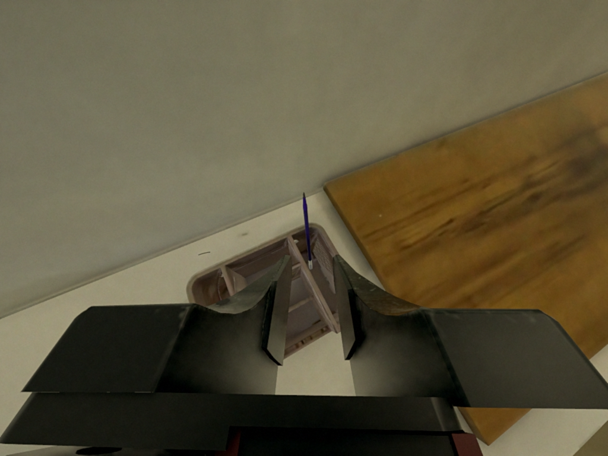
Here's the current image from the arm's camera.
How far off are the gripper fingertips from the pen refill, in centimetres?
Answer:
~5.5 cm
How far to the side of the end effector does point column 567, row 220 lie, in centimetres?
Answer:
39.6 cm to the right
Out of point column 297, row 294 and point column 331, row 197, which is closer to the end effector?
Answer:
Point column 297, row 294
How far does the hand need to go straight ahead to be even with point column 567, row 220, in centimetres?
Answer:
~13.0 cm
